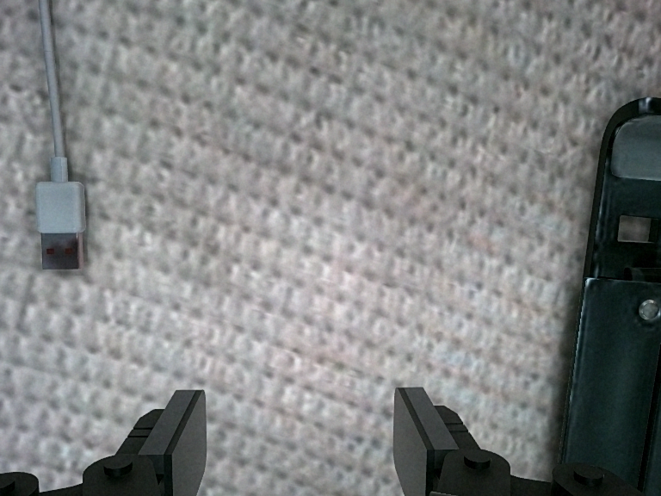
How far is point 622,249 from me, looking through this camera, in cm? 20.2 cm.
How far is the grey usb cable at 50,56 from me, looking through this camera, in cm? 18.8 cm.
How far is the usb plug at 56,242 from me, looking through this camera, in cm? 19.3 cm.
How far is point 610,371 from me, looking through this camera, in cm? 20.0 cm.
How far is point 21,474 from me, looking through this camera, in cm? 10.4 cm.
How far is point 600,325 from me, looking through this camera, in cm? 19.8 cm.
